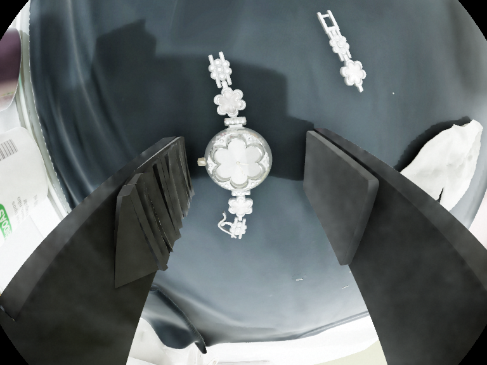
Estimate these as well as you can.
To be in line with the spot at (292, 161), the fingertips should slide 2.2 cm to the right.
Horizontally, the spot at (78, 173) is offset from the gripper to the left.
The gripper's remaining advance to be level with the spot at (292, 161) is 0.8 cm.
Seen from the gripper's frame, the fingertips reach the spot at (309, 206) by moving 3.4 cm to the right, 2.7 cm down and 0.8 cm forward.
The forward offset of the spot at (78, 173) from the gripper's fingertips along the approach axis is 0.9 cm.
